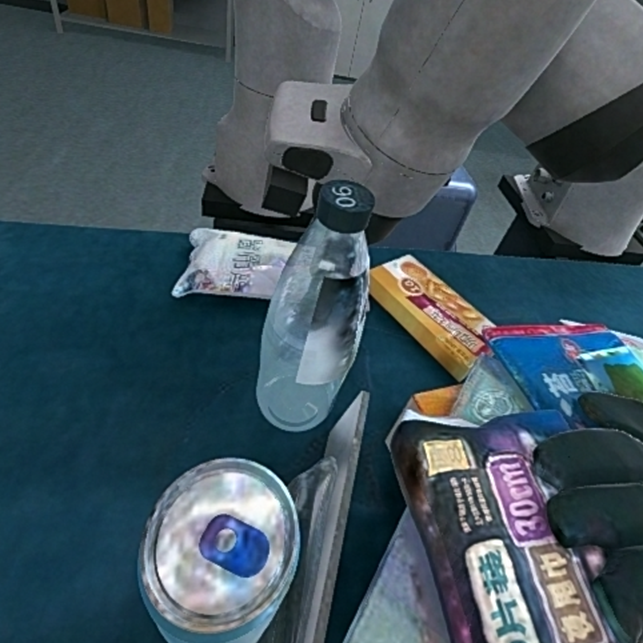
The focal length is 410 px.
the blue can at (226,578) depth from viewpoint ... 0.150 m
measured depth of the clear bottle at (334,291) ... 0.224 m
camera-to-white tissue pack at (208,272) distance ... 0.392 m
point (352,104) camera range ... 0.236 m
